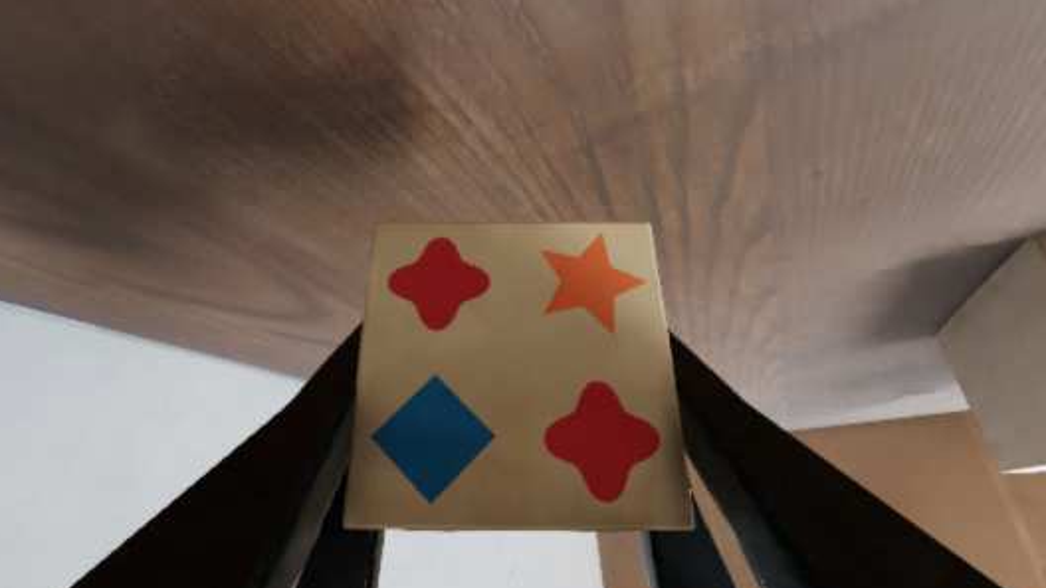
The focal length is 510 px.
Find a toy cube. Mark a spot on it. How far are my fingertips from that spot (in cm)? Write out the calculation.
Where the fingertips would meet: at (508, 329), depth ≈ 11.0 cm
Toy cube: at (565, 379), depth ≈ 7.9 cm
Forward = object depth - fingertip depth = 7.9 - 11.0 = -3.1 cm
Right of the fingertips ≈ 0.8 cm
Down from the fingertips ≈ 0.5 cm
Distance = √(forward² + right² + down²) = √((-3.1)² + 0.8² + 0.5²) = 3.2 cm
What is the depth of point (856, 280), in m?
0.293
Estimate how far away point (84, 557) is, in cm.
26.1
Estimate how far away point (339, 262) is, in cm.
24.1
